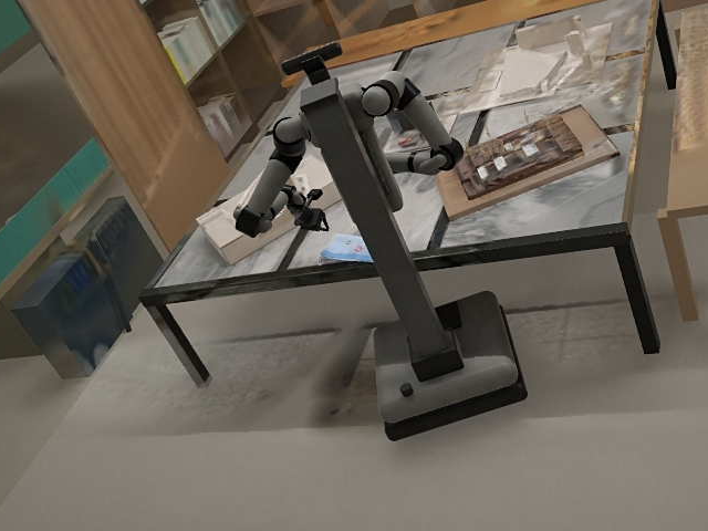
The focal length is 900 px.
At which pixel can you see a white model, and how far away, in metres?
(535, 66), 3.717 metres

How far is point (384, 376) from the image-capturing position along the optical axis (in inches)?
120.49

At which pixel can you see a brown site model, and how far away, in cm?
(572, 135), 314.2 cm

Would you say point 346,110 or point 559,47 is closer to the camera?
point 346,110

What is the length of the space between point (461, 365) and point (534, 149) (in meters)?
0.816

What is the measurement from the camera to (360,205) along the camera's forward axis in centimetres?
261.6

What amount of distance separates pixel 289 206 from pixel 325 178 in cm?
53.1

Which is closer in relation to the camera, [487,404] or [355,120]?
[355,120]

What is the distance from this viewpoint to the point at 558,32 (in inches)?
153.15

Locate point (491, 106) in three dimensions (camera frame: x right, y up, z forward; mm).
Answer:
(561, 647, 3668)

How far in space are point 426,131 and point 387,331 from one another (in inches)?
33.44

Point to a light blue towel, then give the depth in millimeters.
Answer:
(335, 247), 3216 millimeters

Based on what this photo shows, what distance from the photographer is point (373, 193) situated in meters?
2.596

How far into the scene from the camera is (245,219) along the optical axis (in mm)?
2712

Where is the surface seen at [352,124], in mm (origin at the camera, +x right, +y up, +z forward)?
(-5, 397, 2541)

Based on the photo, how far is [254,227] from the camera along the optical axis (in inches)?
106.72

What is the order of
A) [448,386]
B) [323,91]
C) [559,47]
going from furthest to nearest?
1. [559,47]
2. [448,386]
3. [323,91]

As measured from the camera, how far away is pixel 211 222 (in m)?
3.603

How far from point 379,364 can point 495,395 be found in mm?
431

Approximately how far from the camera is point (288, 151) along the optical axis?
2.687m
